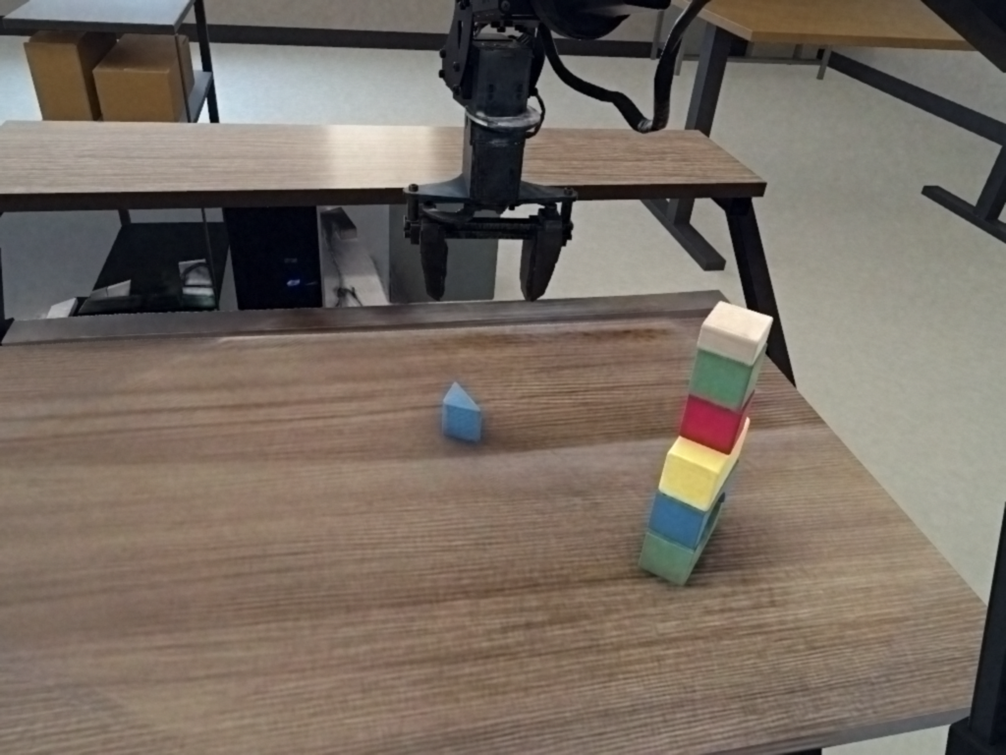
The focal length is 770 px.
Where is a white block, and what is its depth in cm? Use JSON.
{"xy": [723, 333], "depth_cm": 38.2}
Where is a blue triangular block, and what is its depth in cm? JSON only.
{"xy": [460, 420], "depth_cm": 54.3}
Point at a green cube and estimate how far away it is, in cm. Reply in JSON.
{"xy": [727, 378], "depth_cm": 39.5}
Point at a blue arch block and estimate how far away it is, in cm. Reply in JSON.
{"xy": [691, 523], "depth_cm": 43.2}
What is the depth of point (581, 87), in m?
0.355
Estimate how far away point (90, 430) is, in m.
0.531
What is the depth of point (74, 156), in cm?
59.0
